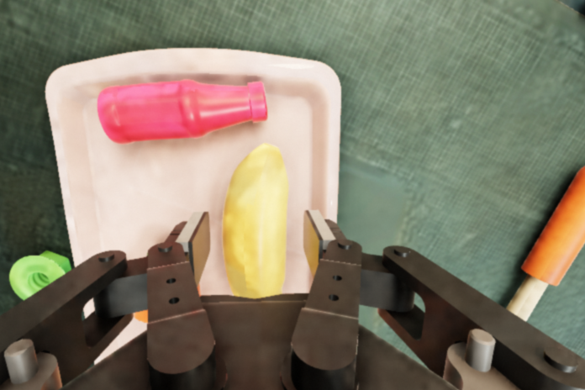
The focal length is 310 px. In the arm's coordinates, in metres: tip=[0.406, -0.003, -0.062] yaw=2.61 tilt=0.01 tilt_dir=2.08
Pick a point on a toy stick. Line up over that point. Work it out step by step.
Toy stick: at (564, 242)
Spot straight below the gripper: (256, 209)
Gap right in the image ~ 0.181 m
Gap up in the image ~ -0.019 m
Image right, in the arm's axes = (cos(yaw), sin(yaw)) = (cos(2.61), sin(2.61)) = (-0.862, 0.507)
Image up, in the arm's axes = (-sin(yaw), cos(yaw)) = (-0.507, -0.862)
Move = gap right * image right + gap up * image up = 0.181 * (-0.862, 0.507) + (-0.019) * (-0.507, -0.862) = (-0.146, 0.108) m
Target = tip + move = (0.406, -0.003) + (-0.146, 0.108) = (0.260, 0.105) m
Length of the move = sqrt((-0.146)**2 + 0.108**2) = 0.182 m
Lined up to begin with (within 0.02 m)? 0.182 >= 0.02, so no
